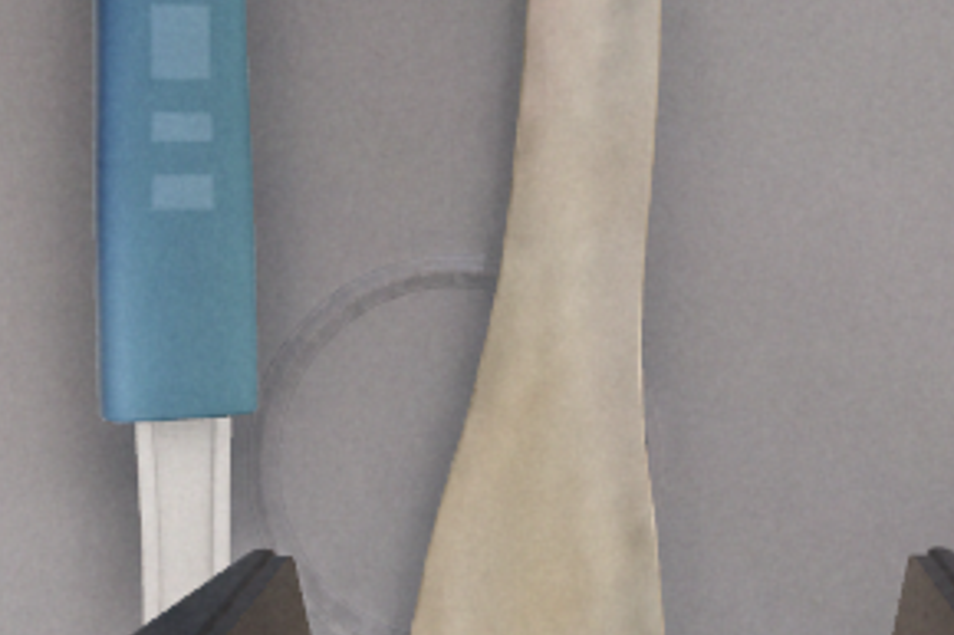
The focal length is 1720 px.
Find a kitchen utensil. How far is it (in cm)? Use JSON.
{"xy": [195, 47], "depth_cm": 15.5}
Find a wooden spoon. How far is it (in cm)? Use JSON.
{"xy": [518, 570], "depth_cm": 16.4}
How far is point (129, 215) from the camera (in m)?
0.153
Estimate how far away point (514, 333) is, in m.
0.163
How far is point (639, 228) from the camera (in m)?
0.163
